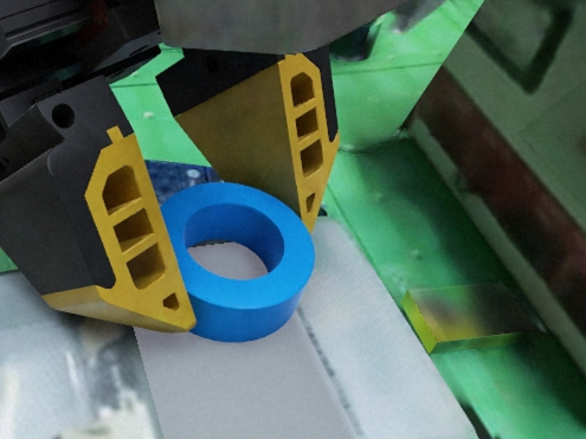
Report the depth value at the blue tape roll at 190,221. 0.208 m
Determine whether the small rectangular block at 448,307 is located at a distance greater than 0.18 m from the camera. Return a boolean. True
When you look at this picture and think about how far things are from the camera, which would you say is nearer, the spot at pixel 244,0 or the spot at pixel 154,233? The spot at pixel 244,0
